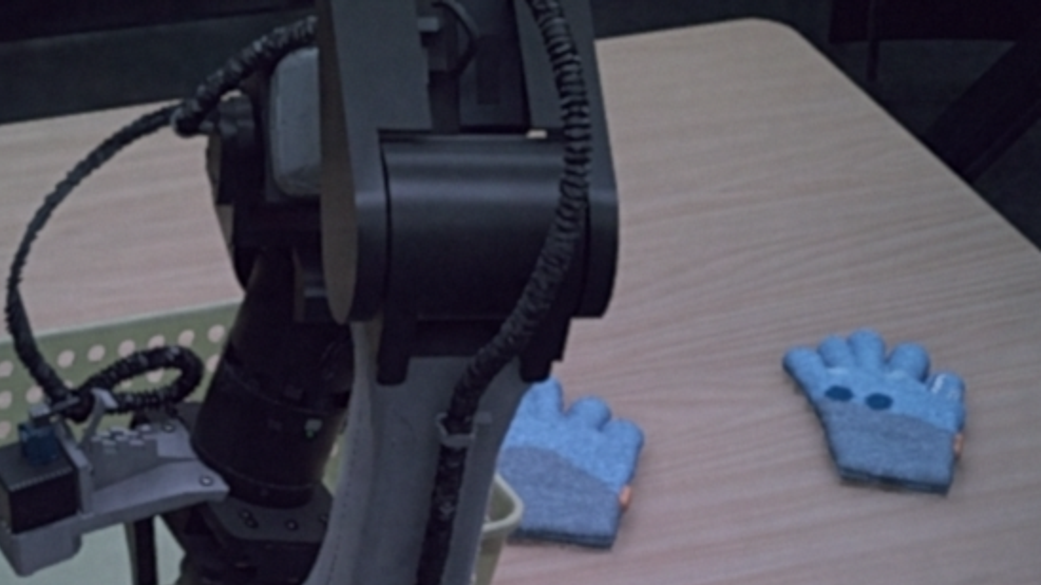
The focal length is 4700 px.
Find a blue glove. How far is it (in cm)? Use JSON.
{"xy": [857, 382], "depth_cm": 226.3}
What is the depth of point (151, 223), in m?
2.36
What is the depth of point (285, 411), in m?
1.87
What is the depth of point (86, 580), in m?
2.08
